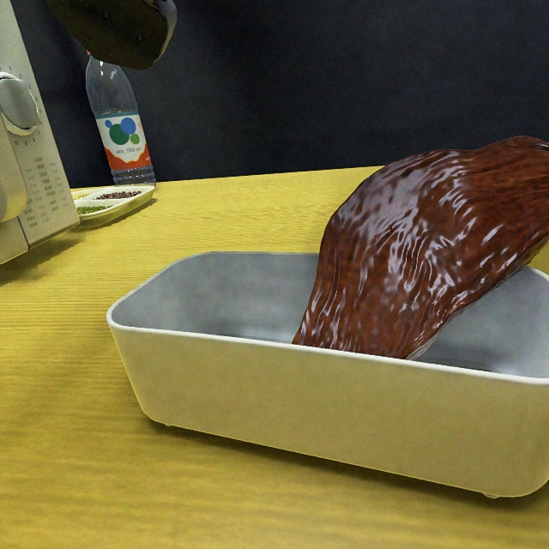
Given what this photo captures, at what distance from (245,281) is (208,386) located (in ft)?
0.23

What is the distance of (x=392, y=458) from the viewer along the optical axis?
0.380ft

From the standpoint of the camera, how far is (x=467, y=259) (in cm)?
13.4

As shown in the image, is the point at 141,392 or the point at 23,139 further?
the point at 23,139

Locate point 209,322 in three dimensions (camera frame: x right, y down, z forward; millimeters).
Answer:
(-34, 26, 203)

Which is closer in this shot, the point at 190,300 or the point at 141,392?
the point at 141,392

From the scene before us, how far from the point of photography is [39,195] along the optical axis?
1.164ft

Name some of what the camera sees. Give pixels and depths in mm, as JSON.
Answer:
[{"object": "clear water bottle", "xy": [136, 163], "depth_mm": 592}, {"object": "white divided plate", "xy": [106, 214], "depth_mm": 457}]

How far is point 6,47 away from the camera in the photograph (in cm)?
32.4

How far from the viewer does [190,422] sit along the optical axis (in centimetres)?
14.2

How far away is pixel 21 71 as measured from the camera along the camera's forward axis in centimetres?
33.9

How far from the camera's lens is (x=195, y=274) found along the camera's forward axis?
192 mm

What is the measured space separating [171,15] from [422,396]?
0.21 meters

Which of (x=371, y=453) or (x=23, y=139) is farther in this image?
(x=23, y=139)

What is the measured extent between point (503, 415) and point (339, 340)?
0.05 meters

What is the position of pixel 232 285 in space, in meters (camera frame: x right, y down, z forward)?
(-0.022, 0.005, 0.194)

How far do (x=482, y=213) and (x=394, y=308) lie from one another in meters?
0.05

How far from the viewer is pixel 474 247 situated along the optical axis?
0.14 meters
